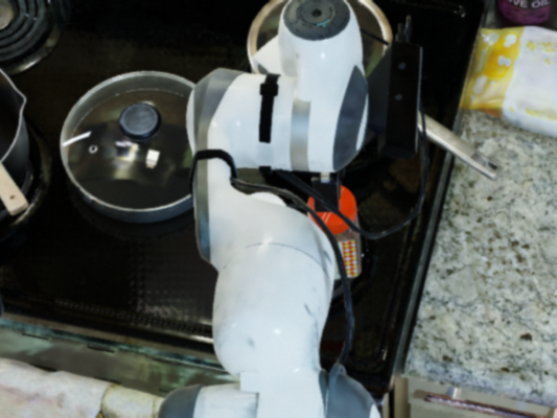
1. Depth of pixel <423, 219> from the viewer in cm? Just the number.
317
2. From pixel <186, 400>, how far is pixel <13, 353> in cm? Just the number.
84
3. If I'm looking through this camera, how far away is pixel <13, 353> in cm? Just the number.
323
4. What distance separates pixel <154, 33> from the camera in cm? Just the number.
334
